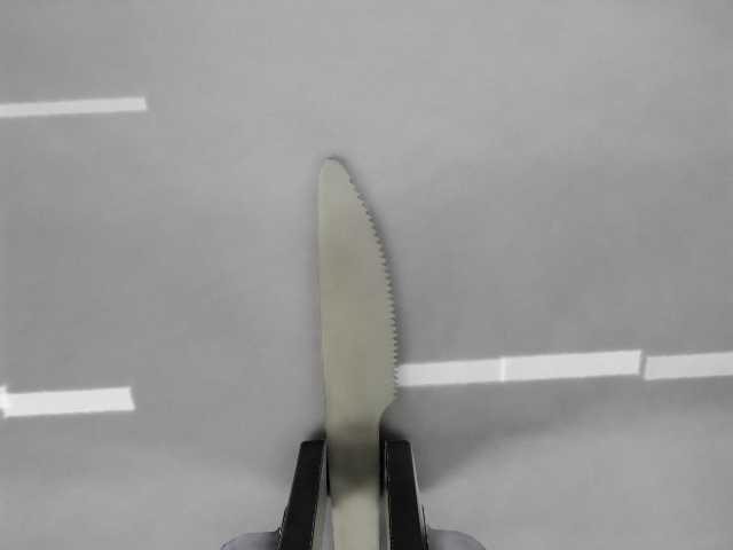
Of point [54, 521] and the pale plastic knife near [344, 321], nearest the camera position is the pale plastic knife near [344, 321].
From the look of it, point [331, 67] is 9.6 centimeters from the camera.
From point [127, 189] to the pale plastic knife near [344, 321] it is 5.6 centimeters.
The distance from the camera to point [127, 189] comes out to 10.4 centimeters.
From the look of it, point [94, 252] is 10.9 centimeters from the camera.
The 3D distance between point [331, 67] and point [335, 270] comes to 4.2 centimeters.
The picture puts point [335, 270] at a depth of 10.8 centimeters.
